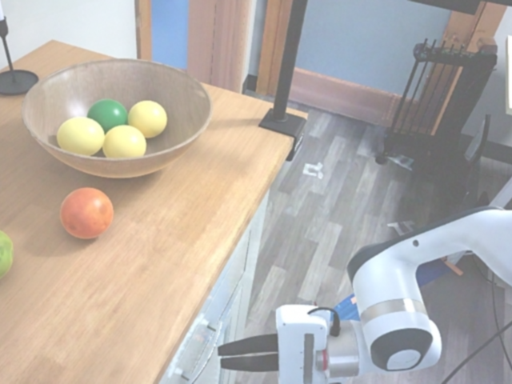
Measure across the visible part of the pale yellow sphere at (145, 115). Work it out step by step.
Actual size ≈ 7.2 cm
Opposite edges: (133, 106), (163, 129)
Apparent size = √((163 − 133)² + (129 − 106)²) = 38 px
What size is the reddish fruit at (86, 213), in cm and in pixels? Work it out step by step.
Actual size ≈ 8.0 cm
Opposite edges: (60, 213), (112, 213)
Apparent size = 112 − 60 = 52 px
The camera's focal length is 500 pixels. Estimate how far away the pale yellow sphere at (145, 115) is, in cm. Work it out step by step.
Depth = focal length × actual size ÷ apparent size = 500 × 7.2 ÷ 38 = 94.7 cm
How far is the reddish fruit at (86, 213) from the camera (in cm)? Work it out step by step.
Depth = focal length × actual size ÷ apparent size = 500 × 8.0 ÷ 52 = 76.9 cm
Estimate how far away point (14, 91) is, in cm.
111.5
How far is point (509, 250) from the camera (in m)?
0.592
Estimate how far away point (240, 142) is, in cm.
105.0
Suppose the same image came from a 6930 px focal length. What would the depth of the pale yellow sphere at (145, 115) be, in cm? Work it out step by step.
Depth = focal length × actual size ÷ apparent size = 6930 × 7.2 ÷ 38 = 1313.1 cm
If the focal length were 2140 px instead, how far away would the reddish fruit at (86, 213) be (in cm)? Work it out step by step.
Depth = focal length × actual size ÷ apparent size = 2140 × 8.0 ÷ 52 = 329.2 cm
